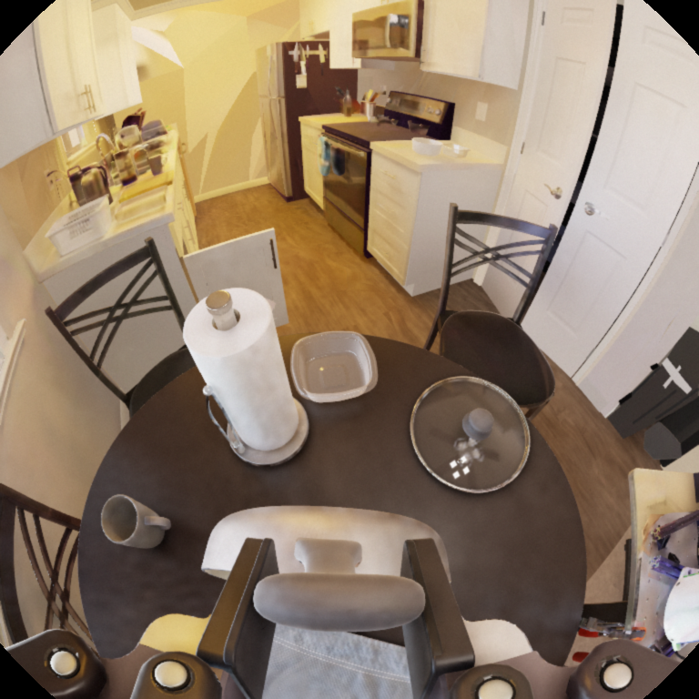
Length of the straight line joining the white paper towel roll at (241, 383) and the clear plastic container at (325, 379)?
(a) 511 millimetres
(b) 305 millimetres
(b) 305 millimetres

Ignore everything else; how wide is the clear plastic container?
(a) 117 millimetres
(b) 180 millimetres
(b) 180 millimetres

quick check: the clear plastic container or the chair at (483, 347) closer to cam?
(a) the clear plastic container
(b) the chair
(a) the clear plastic container

